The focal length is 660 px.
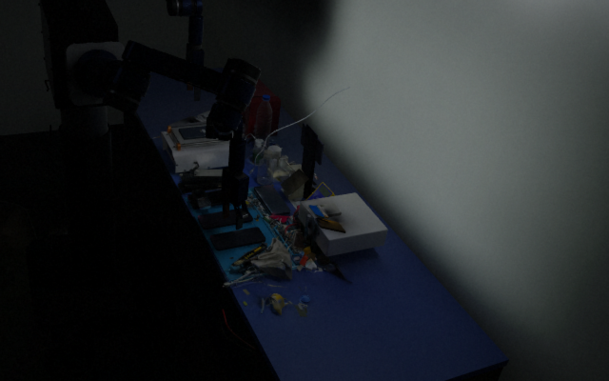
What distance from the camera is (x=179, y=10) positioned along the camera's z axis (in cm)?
213.1

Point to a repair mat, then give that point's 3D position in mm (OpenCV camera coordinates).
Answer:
[239,250], at (-202, 187, 2045)

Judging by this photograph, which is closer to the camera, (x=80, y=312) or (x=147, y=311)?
(x=80, y=312)

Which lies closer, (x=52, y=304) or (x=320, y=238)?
(x=320, y=238)

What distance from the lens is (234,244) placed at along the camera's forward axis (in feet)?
6.725

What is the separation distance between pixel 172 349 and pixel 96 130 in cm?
97.8

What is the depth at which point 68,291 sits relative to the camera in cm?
232.6

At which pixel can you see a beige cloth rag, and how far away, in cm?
(283, 267), 193.9 cm

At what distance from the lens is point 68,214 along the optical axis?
2230mm

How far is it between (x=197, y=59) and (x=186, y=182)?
0.422m

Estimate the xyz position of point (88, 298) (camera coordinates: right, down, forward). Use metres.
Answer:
(-0.758, 0.378, 2.311)

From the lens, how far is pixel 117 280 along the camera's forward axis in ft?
7.891

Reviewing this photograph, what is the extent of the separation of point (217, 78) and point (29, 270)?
129.2 centimetres

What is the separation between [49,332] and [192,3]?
1.200 m

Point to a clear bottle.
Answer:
(265, 176)

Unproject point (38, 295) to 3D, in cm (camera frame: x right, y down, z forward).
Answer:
(-92.4, 36.5, 229.2)

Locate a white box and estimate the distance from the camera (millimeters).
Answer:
[362, 237], 2016 millimeters

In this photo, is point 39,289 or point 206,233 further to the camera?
point 39,289

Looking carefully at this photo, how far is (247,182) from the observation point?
77.72 inches

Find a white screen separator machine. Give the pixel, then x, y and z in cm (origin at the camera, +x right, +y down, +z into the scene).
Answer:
(213, 150), at (-32.6, -14.5, 236.4)

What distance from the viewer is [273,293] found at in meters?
1.883

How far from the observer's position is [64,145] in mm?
2072
